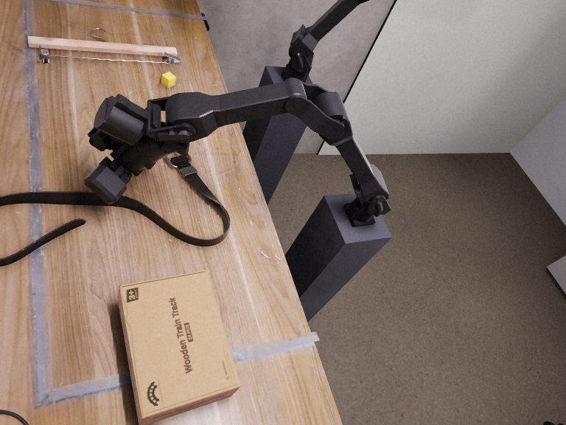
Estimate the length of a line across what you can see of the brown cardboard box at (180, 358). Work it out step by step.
Actual span ≈ 21.0 cm
Edge pixels: (166, 276), (190, 410)
Span in the image = √((190 − 166)² + (410 − 276)²) = 136 px
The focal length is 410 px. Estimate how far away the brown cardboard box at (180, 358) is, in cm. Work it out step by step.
Distance = focal length × actual span / span in the image = 410 × 21.0 / 136 = 63.3 cm
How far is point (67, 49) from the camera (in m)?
1.021
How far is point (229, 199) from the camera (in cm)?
92.1
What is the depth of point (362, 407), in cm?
164.2
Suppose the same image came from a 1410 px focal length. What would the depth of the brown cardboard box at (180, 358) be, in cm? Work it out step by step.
Distance = focal length × actual span / span in the image = 1410 × 21.0 / 136 = 217.7 cm
